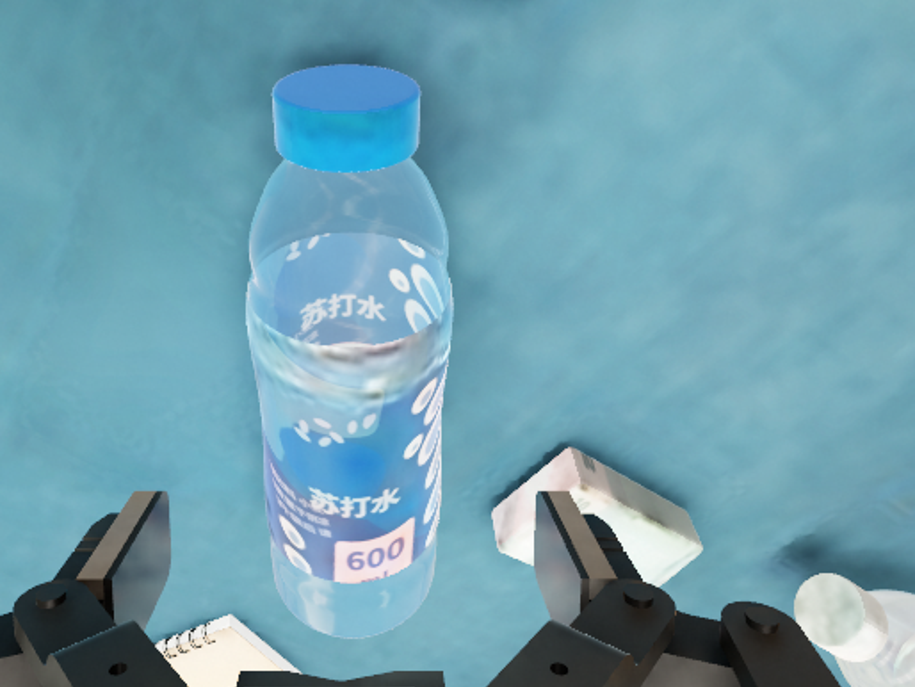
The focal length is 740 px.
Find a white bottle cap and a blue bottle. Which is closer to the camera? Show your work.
White bottle cap: pixel (855, 620), depth ≈ 32.2 cm
Blue bottle: pixel (374, 410), depth ≈ 22.3 cm
Compare the depths: 22.3 < 32.2
Answer: blue bottle
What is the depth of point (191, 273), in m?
0.277
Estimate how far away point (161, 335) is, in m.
0.293
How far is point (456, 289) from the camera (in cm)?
28.2
